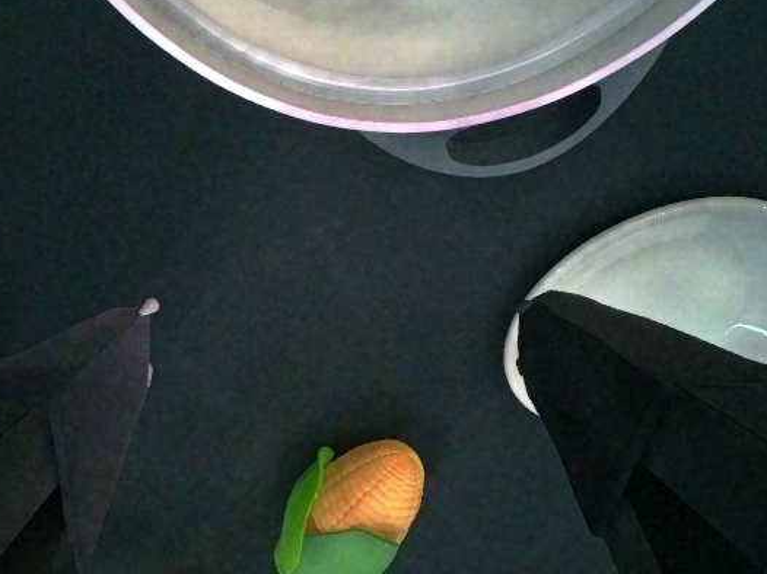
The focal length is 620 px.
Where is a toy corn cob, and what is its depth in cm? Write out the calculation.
Location: (337, 520)
Edge pixels: (285, 506), (418, 506)
Apparent size = 418 - 285 = 133 px
Real size ≈ 5.0 cm
Depth = focal length · real size / apparent size = 620 · 5.0 / 133 = 23.3 cm
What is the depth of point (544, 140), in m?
0.117
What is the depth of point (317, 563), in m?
0.221
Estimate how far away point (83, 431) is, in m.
0.067
